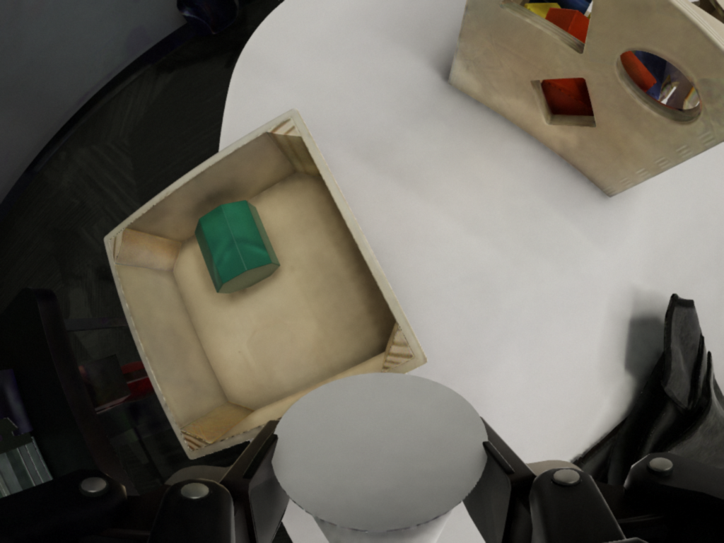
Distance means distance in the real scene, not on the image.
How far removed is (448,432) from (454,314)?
0.128 metres

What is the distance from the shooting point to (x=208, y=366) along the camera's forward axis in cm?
19.8

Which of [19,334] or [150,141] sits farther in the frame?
[150,141]

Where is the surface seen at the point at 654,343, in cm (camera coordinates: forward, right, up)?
(17.8, 21.1, -5.2)

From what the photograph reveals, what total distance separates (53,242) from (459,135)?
1721mm

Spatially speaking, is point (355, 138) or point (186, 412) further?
point (355, 138)

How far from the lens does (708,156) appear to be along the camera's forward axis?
180 mm

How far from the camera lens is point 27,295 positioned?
0.119m

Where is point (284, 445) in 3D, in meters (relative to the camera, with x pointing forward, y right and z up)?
(0.070, -0.018, -0.040)

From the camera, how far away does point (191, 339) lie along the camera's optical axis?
0.639 feet

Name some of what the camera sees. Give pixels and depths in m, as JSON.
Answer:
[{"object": "green block", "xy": [226, 246], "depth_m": 0.167}, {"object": "small white cup", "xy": [392, 474], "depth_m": 0.061}]

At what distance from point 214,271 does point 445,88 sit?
187 mm

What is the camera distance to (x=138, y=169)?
1066 millimetres

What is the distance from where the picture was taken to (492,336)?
0.629 feet

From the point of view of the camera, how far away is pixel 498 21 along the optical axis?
127 mm

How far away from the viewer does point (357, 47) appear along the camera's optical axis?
0.213 meters

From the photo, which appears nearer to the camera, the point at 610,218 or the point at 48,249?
the point at 610,218

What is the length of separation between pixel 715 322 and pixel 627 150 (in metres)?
0.184
